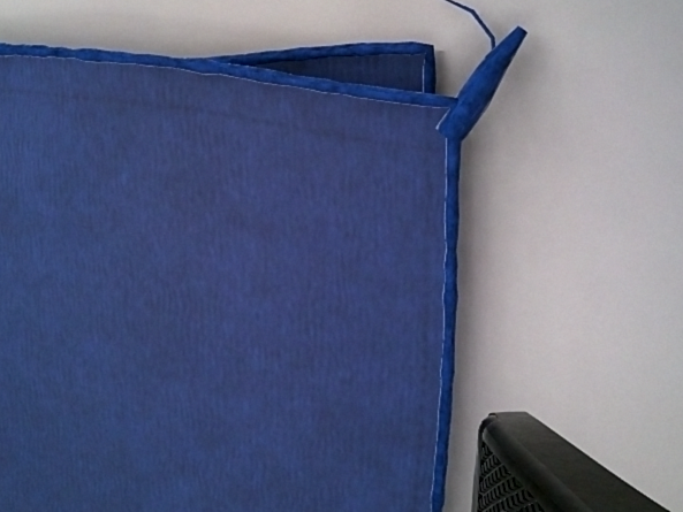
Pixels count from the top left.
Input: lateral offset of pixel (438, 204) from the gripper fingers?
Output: Lining my fingers up with pixel (438, 204) takes a sideways move of 4.1 centimetres right.
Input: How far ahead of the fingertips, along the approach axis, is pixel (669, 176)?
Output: Looking down the gripper's axis, the fingertips are behind pixel (669, 176) by 5.0 centimetres.
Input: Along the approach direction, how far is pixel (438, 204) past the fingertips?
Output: Moving straight along its axis, the tool tip reaches the level of pixel (438, 204) after 5.9 centimetres.
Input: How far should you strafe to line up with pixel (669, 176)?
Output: Compared with the fingertips, pixel (669, 176) sits off to the side by 7.8 centimetres right.
